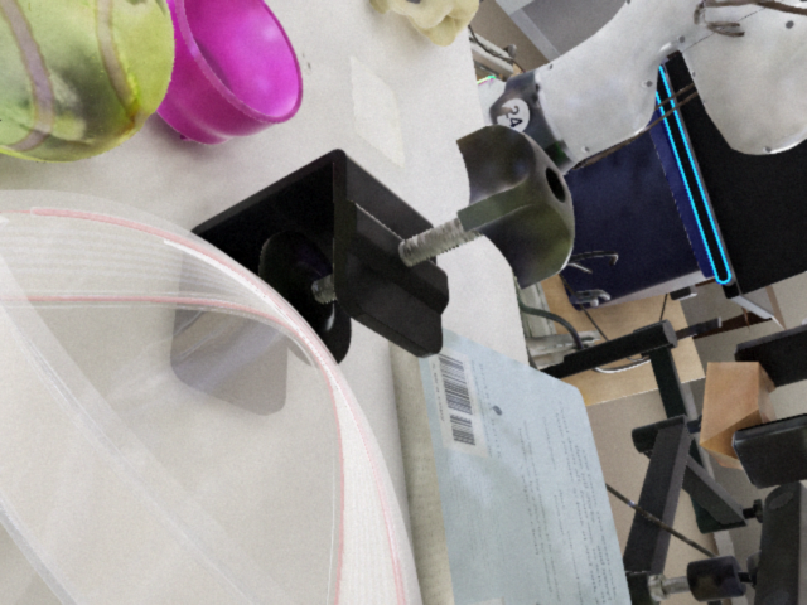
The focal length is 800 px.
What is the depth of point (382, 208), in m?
0.24
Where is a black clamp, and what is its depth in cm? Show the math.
Pixel: (382, 247)
Edge pixels: (350, 156), (441, 319)
Size in pixels = √((441 − 350)² + (319 − 156)²) = 187 px
Real size ≈ 5.6 cm
Depth = focal length × real size / size in pixels = 800 × 5.6 / 187 = 24.0 cm
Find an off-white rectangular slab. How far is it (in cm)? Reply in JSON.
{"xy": [378, 119], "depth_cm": 40.9}
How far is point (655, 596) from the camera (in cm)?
54.9
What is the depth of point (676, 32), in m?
0.76
